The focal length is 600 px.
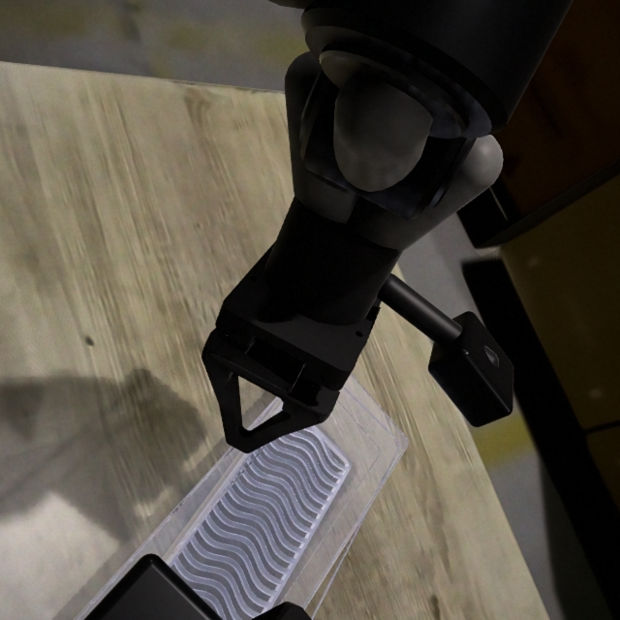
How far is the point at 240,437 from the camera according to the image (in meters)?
0.325

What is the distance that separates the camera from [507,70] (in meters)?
0.145

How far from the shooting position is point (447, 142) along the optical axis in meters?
0.194

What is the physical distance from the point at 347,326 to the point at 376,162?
0.410ft

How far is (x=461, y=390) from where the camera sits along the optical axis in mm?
281

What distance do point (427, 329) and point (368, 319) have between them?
29 mm

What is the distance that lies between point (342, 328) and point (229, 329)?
54 millimetres

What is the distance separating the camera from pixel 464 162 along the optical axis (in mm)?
210

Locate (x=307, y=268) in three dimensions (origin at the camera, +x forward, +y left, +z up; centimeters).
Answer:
(26.6, 0.1, 1.8)

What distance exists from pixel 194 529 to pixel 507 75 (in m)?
0.328

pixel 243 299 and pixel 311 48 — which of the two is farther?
pixel 243 299

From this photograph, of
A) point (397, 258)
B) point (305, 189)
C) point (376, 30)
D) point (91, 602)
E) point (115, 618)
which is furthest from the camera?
point (91, 602)

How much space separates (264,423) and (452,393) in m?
0.100

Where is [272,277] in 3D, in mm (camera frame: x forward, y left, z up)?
(282, 18, 15)

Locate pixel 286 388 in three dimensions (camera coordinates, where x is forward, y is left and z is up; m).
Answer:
(0.275, 0.011, -0.036)

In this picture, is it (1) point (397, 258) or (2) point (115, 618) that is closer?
(2) point (115, 618)

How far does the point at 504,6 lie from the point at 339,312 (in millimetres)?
159

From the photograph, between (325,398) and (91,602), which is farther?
(91,602)

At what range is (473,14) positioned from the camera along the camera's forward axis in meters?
0.136

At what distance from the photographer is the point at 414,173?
0.200 metres

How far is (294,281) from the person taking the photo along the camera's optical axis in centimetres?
27.2

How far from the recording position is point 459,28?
136mm

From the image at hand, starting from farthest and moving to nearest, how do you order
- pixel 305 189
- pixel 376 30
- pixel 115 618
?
1. pixel 305 189
2. pixel 115 618
3. pixel 376 30
